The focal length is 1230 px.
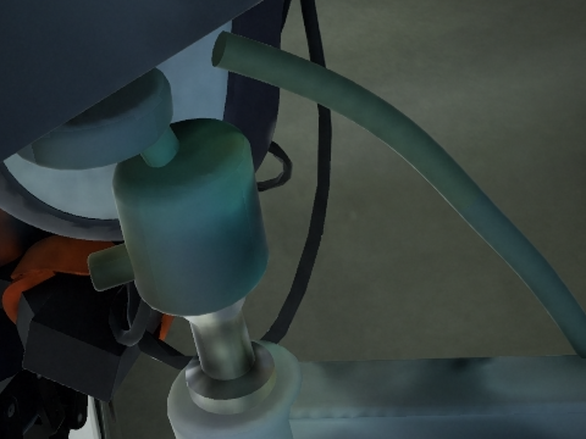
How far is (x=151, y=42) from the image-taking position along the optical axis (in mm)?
219

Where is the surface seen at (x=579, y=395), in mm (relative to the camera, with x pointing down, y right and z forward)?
(36, 59, 252)

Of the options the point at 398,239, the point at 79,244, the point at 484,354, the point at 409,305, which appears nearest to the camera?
the point at 79,244

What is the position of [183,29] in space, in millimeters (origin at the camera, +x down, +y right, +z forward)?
(-35, -20, 226)

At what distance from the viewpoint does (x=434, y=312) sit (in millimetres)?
2264

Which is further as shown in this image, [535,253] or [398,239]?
[398,239]

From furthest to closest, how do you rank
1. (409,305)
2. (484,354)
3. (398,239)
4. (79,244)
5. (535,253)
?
(398,239)
(409,305)
(484,354)
(79,244)
(535,253)

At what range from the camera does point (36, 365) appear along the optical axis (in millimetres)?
435

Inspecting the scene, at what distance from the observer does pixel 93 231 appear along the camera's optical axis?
1.175 feet

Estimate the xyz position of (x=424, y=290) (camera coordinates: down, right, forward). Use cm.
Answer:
(13.5, 24.8, 232.5)

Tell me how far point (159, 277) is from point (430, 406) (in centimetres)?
6.4

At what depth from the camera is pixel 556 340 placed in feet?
7.088

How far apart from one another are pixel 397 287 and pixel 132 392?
0.542 m

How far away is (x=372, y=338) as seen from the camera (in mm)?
2217

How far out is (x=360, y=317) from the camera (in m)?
2.273

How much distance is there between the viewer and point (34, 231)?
18.73 inches

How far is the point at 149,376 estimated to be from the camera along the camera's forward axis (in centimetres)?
218.8

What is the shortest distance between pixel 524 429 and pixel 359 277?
6.990 ft

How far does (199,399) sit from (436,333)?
1.977 m

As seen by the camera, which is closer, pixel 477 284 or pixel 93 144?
pixel 93 144

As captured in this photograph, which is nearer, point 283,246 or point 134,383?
point 134,383

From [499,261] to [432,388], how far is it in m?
2.155

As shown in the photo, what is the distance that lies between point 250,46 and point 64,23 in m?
0.031
